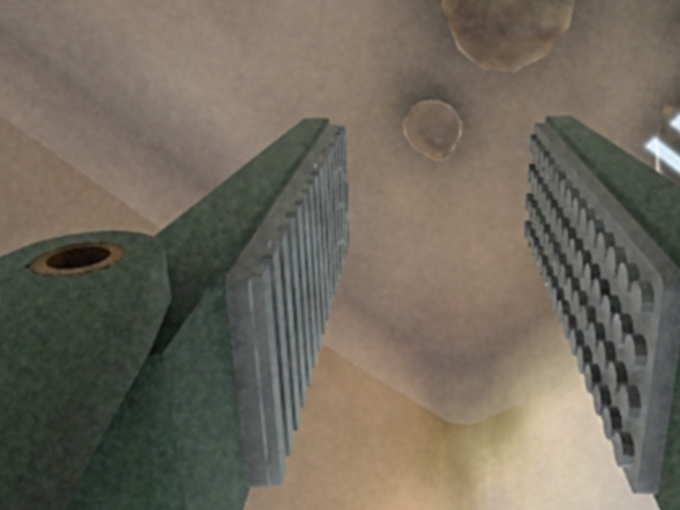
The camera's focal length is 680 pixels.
Does the robot need to move its hand up or down, as its camera sees things, to point at the surface at x=510, y=432?
down
What's the along-axis gap between the gripper tips and the surface at x=562, y=418, in cm? Number only.
1.9
To have my jaws aim straight at the surface at x=562, y=418, which way in my camera view: up or down?
down
Would the surface at x=510, y=432 remain out ahead of the end effector after it moves 4.3 cm forward? Answer yes or no.
no
Lateral offset direction of the surface at x=562, y=418 relative to the TCP: left or right?
right
Is the surface at x=57, y=171 at a distance of less than 5 cm from the tips of the gripper fingers? Answer yes or no.
no
